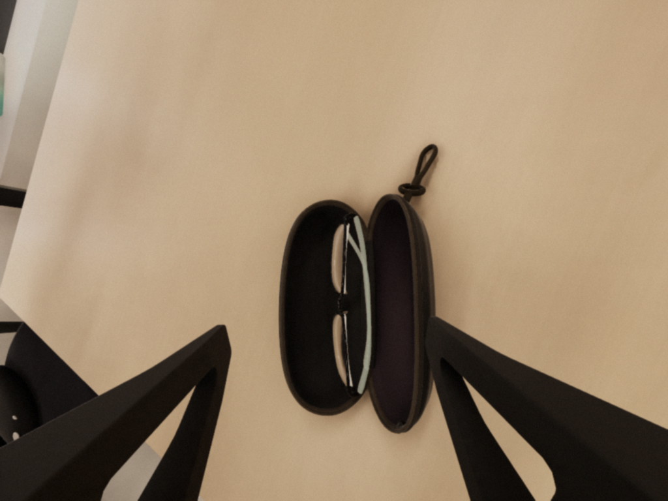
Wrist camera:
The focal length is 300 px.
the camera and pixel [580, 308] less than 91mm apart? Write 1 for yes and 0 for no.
0

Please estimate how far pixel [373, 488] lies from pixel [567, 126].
312mm

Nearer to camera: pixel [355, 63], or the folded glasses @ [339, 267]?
the folded glasses @ [339, 267]

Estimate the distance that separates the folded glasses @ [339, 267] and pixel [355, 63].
191mm

